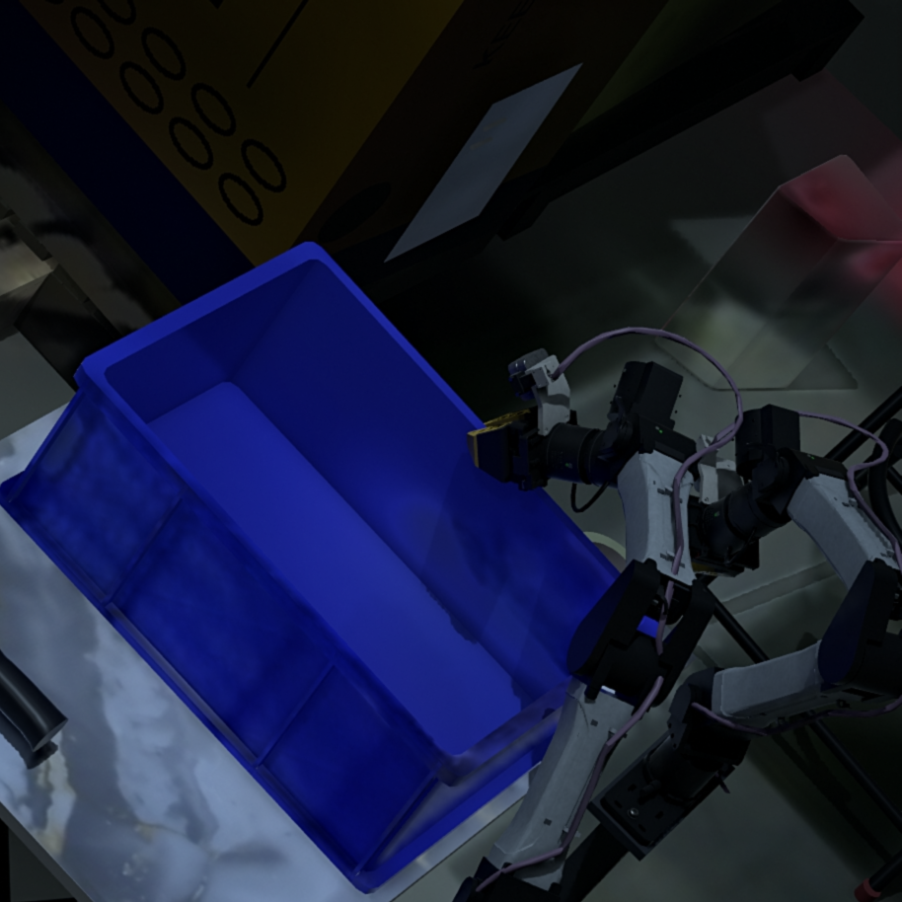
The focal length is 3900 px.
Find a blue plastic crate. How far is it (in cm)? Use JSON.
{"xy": [250, 442], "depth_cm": 412.5}
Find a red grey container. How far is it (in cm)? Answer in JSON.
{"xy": [799, 284], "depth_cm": 582.8}
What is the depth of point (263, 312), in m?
4.065
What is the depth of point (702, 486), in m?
4.146
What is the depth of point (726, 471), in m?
4.180
